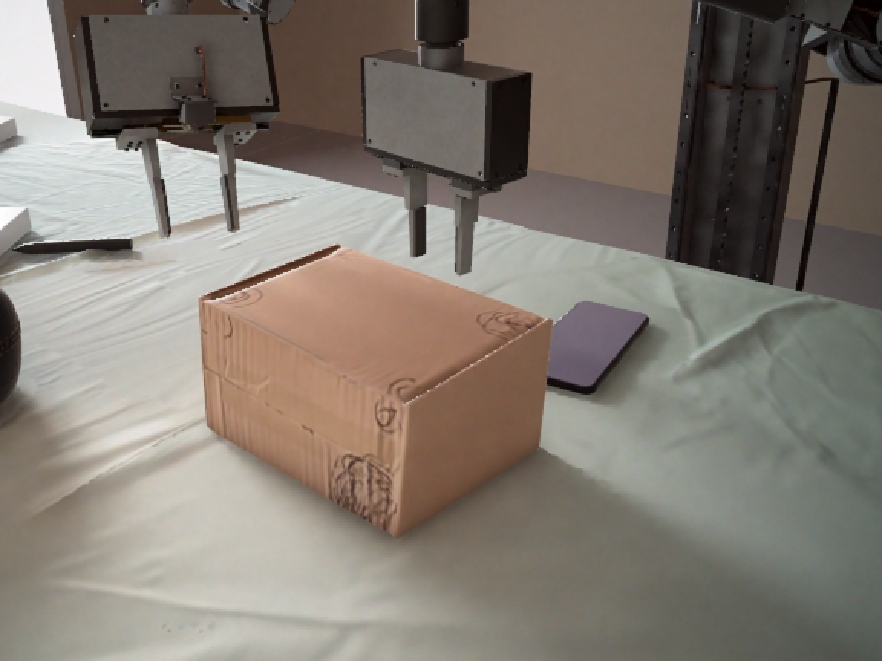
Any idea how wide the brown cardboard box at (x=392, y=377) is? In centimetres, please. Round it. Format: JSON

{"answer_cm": 25}

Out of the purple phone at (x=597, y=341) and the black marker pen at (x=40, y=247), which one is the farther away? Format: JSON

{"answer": "black marker pen"}

